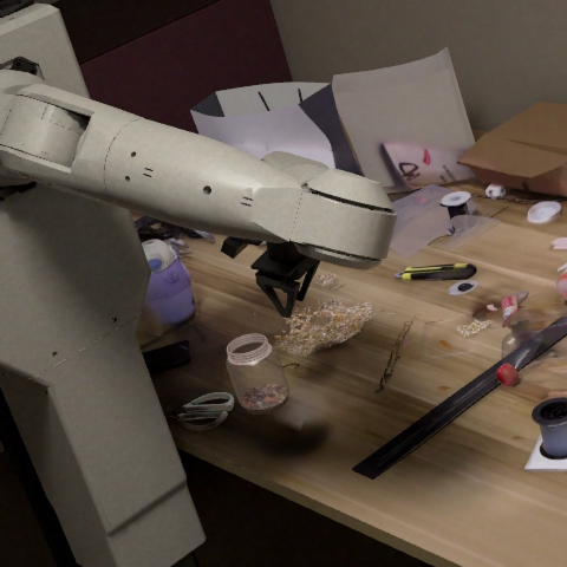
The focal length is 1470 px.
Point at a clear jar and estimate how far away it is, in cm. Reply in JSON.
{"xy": [254, 359], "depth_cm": 232.5}
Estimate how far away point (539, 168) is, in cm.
275.8
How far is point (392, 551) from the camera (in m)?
3.208
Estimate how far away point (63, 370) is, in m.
2.103
